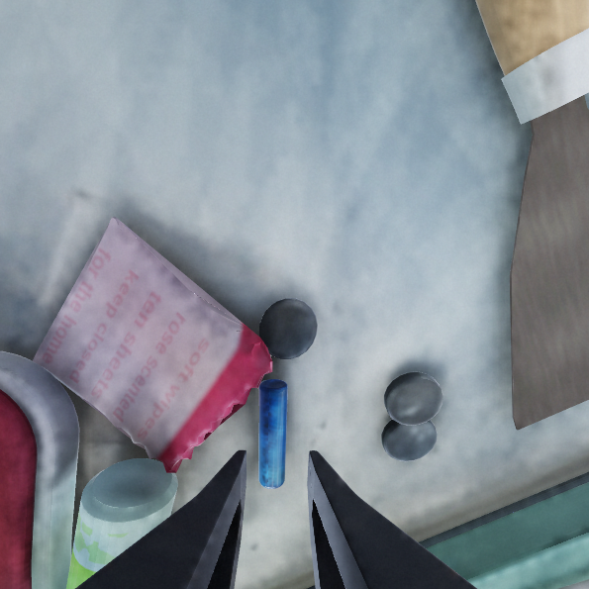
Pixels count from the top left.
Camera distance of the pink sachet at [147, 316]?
3.9 inches
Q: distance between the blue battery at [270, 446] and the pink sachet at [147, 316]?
2.5 inches
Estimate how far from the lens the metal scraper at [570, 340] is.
4.2 inches
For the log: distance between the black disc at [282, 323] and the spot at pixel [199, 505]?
2.3 inches
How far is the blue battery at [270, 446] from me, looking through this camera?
4.2 inches
